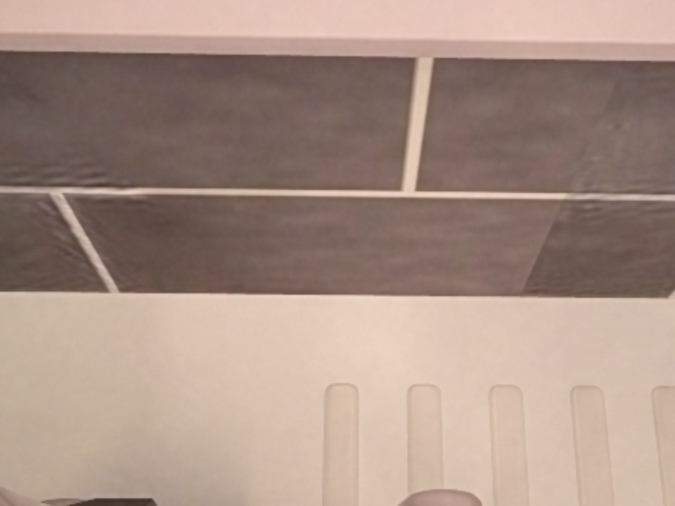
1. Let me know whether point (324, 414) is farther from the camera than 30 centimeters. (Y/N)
N.
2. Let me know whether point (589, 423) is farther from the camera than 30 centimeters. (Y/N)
N.
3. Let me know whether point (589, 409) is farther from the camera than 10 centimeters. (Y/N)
Y.
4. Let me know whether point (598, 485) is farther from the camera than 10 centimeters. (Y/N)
Y.
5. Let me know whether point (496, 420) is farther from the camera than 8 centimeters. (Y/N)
Y.
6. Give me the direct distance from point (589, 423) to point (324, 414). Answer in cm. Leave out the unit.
5.7
